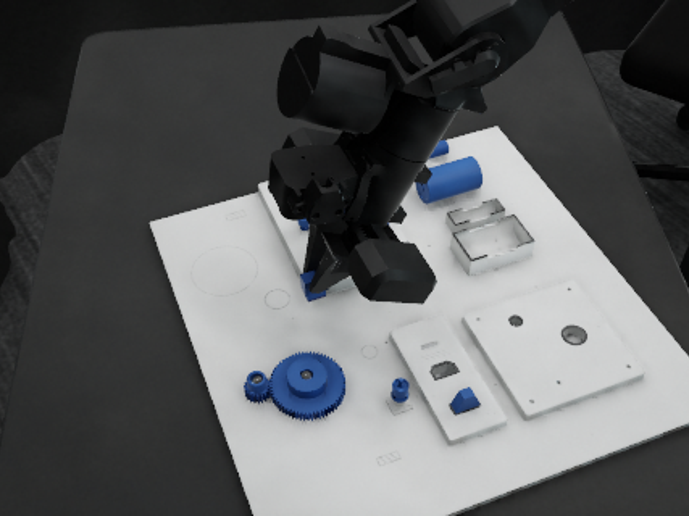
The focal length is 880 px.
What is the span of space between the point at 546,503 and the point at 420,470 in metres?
0.096

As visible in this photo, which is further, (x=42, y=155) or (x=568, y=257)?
(x=42, y=155)

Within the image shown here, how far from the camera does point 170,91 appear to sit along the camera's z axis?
39.91 inches

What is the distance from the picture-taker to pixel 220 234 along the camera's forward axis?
0.848 m

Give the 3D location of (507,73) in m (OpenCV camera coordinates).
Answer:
(0.189, -0.215, 1.030)

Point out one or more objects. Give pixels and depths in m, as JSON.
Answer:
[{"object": "large blue gear", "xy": [289, 387], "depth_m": 0.710}, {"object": "thick blue cylinder", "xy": [457, 181], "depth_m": 0.859}]

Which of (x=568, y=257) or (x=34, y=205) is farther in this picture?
(x=34, y=205)

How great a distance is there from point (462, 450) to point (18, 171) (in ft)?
5.368

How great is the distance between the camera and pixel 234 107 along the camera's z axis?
0.992m

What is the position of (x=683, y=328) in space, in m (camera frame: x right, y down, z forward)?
(0.294, 0.061, 0.776)

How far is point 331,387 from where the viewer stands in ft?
2.348

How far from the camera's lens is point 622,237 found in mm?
850

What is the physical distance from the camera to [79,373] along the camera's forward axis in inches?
29.36

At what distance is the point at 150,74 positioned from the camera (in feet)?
3.397

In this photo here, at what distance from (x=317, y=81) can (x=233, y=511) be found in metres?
0.324

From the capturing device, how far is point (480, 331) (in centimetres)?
75.5

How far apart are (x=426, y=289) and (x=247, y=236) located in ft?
0.806

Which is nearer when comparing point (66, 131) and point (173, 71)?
point (66, 131)
